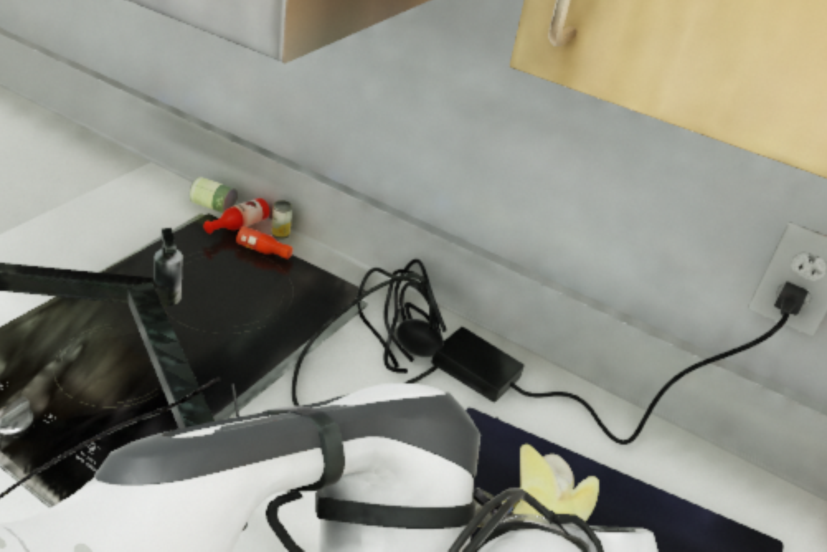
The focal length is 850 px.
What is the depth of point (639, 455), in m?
0.973
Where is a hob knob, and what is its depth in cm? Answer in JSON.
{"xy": [15, 418], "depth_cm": 90.2}
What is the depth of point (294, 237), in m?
1.253
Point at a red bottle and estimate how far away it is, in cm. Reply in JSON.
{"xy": [259, 212], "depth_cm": 125.0}
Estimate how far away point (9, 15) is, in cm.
147.2
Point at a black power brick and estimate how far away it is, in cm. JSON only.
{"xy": [489, 380], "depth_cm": 101.2}
